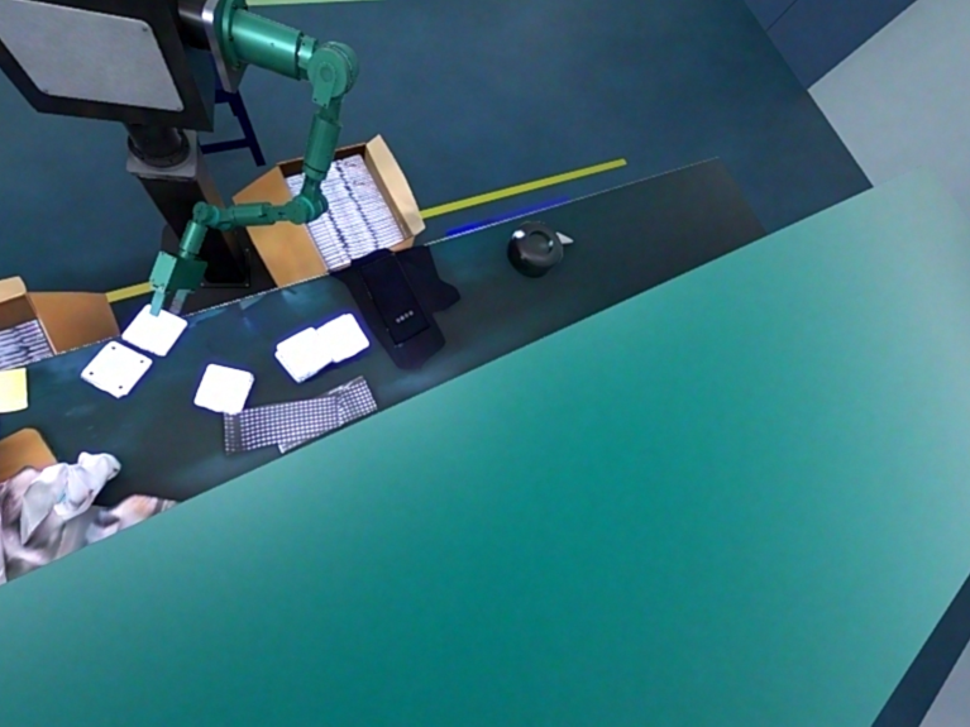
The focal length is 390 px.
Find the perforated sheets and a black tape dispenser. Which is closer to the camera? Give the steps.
Perforated sheets: at (302, 420), depth ≈ 117.5 cm
Black tape dispenser: at (524, 252), depth ≈ 146.9 cm
Comparison: 117.5 < 146.9
Closer: perforated sheets
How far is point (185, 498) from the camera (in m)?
1.045
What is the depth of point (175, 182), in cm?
102.9
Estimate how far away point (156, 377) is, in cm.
110.1
